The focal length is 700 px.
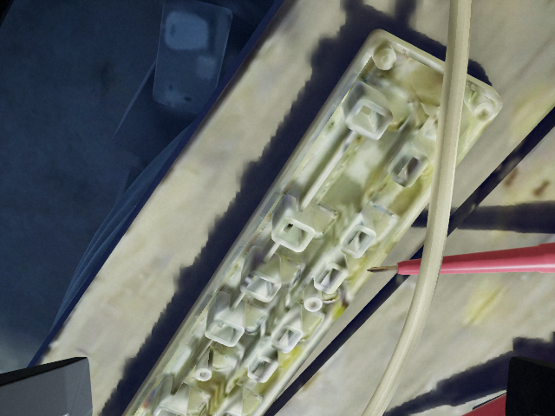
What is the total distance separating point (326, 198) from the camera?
0.296m

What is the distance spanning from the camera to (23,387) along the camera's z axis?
11.3 centimetres

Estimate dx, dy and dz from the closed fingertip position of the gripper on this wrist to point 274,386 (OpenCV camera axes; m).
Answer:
(-0.006, 0.050, 0.194)

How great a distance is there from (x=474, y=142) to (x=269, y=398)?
0.161m

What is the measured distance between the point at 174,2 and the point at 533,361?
74.8cm

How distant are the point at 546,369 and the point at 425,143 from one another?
0.543 ft

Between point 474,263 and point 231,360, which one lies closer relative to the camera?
point 474,263

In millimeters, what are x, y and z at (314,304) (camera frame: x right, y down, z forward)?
(16, 42, 306)

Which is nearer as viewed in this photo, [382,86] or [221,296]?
[382,86]

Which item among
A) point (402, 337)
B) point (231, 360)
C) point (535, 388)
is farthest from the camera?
point (231, 360)

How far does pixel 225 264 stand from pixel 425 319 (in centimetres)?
8.8

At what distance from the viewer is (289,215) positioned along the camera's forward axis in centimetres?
28.0

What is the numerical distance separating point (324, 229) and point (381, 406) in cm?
7.9

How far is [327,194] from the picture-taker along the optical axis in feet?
0.967

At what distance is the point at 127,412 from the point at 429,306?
0.168 m

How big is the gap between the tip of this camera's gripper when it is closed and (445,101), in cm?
13.3

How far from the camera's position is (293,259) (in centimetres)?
31.1

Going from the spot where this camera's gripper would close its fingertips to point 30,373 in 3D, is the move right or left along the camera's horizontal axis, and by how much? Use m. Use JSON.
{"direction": "left", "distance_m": 0.046}

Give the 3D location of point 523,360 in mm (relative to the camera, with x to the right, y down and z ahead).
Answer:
(49, 31, 140)

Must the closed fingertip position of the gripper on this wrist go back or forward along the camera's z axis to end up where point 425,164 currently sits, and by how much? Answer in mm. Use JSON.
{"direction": "forward", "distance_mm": 117}

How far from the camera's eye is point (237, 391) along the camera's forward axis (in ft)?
1.132

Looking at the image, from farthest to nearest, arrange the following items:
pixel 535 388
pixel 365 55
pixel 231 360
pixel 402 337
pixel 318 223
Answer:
pixel 231 360 > pixel 318 223 > pixel 402 337 > pixel 365 55 > pixel 535 388

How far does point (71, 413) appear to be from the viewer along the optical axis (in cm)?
13.6

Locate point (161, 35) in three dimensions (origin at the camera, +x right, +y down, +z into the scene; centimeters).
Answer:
(-13.7, -20.4, 82.9)

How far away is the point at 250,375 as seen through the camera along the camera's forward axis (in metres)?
0.321

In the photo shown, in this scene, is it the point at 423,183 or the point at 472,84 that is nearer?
the point at 472,84

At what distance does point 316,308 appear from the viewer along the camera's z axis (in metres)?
0.305
